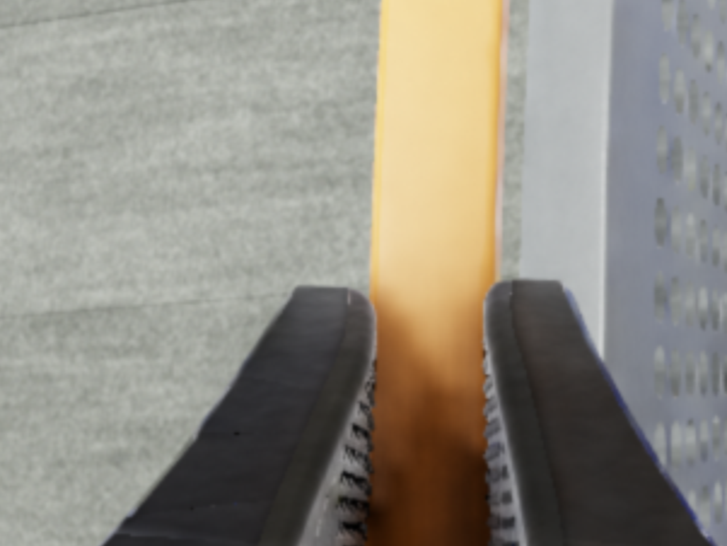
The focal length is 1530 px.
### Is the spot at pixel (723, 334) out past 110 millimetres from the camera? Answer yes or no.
Yes.

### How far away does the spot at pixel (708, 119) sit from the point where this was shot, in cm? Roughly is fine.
24

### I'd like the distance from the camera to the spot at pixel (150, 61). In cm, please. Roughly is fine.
128

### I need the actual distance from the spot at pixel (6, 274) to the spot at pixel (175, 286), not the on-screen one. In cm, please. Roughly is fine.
16

